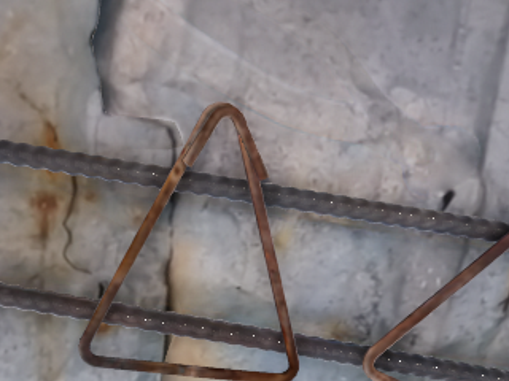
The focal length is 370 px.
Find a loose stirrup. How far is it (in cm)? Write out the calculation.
Pixel: (209, 126)
Edges: (186, 375), (213, 103)
Size in the image = √((213 - 186)² + (375 - 103)²) = 273 px
True size ≈ 13.0 cm
Depth = focal length · true size / size in the image = 370 · 13.0 / 273 = 17.6 cm
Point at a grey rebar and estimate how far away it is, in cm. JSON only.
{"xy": [61, 157], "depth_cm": 17.2}
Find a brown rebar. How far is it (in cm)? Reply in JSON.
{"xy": [73, 308], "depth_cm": 18.3}
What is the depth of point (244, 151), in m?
0.168
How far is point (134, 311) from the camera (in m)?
0.186
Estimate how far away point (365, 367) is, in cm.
18.6
